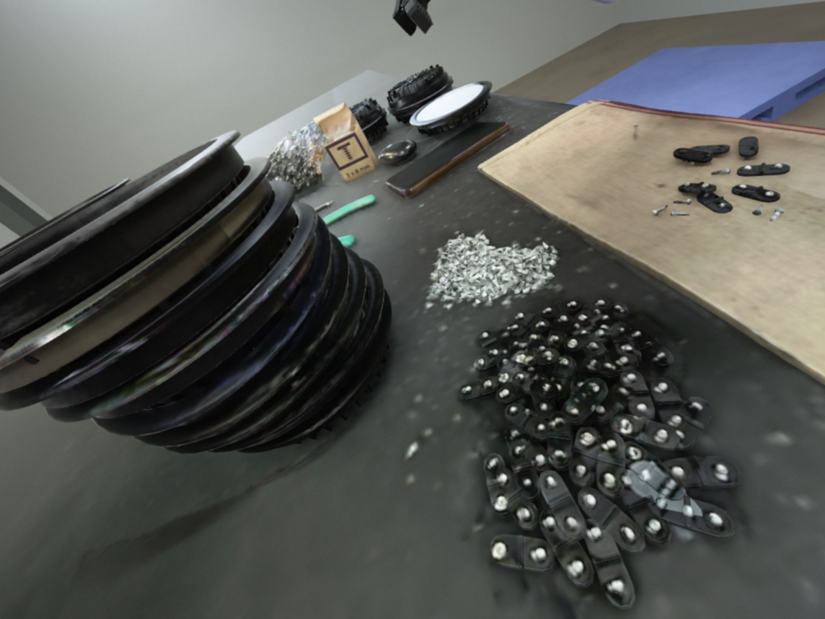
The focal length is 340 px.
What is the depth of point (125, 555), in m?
0.199
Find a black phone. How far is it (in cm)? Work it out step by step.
Position in the image: (466, 149)
Edges: (393, 191), (501, 122)
Span in pixels = √((501 - 393)² + (191 - 122)²) = 128 px
Actual span ≈ 16.9 cm
Distance from the camera = focal length × actual span / span in pixels = 340 × 16.9 / 128 = 44.9 cm
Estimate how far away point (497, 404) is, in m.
0.175
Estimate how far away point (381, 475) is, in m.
0.172
